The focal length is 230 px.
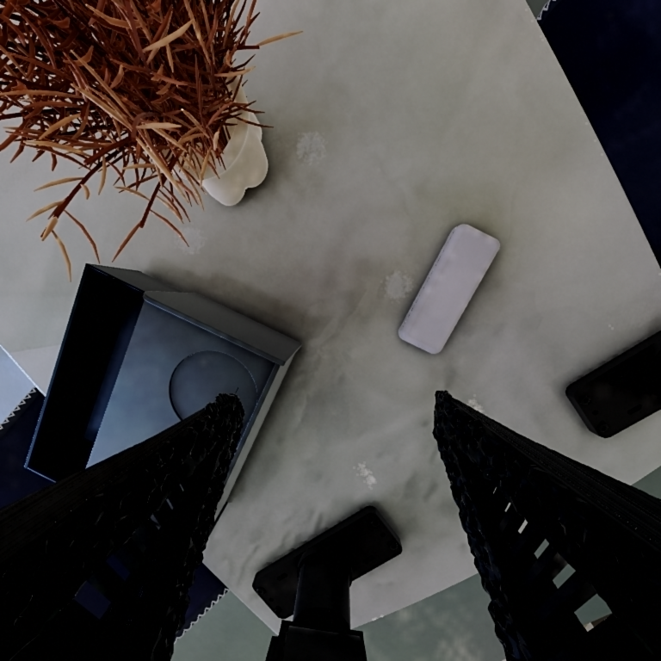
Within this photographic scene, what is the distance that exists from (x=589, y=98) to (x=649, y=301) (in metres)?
0.334

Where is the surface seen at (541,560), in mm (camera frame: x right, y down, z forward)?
(46, 50, 50)

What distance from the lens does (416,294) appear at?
260mm

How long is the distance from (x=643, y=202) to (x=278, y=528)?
0.724 metres

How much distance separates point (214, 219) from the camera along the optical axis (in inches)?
10.23

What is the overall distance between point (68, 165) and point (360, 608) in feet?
2.192

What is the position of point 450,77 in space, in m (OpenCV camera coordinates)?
(0.121, -0.254, 0.231)

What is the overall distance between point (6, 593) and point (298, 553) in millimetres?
369

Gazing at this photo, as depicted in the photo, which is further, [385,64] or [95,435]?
[95,435]

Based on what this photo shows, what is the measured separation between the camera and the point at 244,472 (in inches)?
11.82

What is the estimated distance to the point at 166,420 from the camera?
0.217 m

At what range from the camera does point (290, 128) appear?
0.244m

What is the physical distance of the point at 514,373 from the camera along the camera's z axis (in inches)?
10.48

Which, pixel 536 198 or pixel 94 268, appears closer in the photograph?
pixel 94 268

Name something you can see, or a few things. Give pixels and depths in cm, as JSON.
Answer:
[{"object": "white rounded rectangular block", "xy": [469, 249], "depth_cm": 23.4}, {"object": "reddish-brown artificial plant", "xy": [135, 79], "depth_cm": 12.4}]

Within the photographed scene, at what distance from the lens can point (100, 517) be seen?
42 millimetres

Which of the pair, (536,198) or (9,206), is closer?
(536,198)

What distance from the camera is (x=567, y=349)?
10.22 inches
